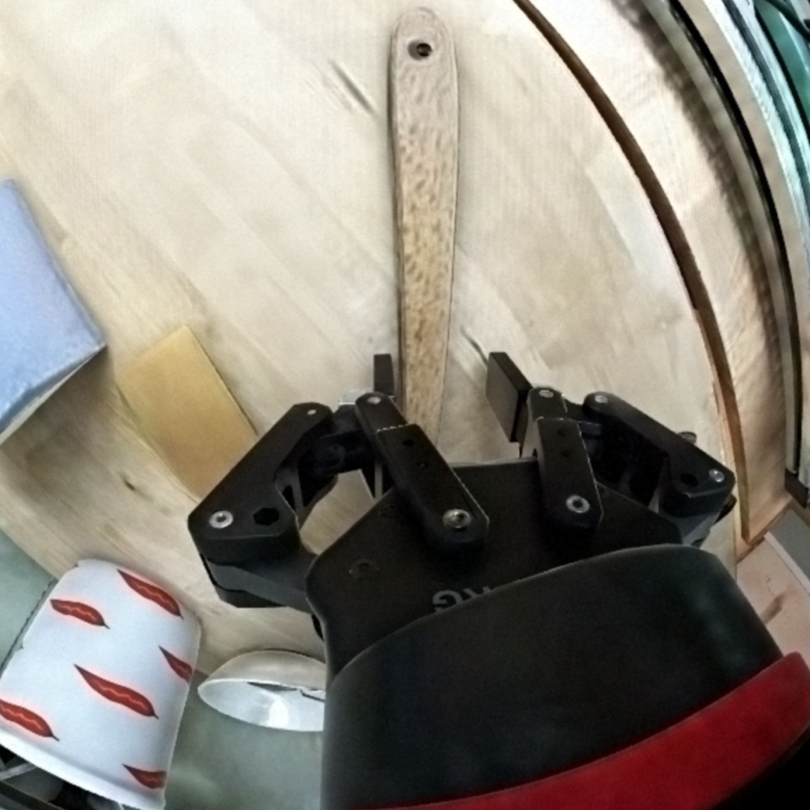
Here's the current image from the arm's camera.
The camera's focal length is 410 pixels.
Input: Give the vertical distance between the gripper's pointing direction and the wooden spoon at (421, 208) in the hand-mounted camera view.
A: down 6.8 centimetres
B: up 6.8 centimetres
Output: B
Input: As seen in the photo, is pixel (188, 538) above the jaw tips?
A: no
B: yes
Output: A
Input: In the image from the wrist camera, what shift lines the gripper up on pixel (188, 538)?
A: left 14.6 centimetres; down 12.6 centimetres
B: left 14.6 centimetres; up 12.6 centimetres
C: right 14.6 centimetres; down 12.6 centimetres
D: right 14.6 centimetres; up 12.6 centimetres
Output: A
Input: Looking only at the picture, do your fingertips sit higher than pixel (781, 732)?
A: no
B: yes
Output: B
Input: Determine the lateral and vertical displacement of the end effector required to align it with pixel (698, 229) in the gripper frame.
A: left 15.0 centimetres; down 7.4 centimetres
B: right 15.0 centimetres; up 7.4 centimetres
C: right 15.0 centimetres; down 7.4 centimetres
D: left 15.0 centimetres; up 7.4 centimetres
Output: B
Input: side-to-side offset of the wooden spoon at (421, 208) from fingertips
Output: left 0.9 centimetres
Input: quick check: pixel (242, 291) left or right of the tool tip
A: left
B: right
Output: A
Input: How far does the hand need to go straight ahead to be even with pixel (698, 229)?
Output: 2.2 centimetres
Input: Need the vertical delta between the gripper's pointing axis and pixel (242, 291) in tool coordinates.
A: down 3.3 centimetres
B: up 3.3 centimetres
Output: B
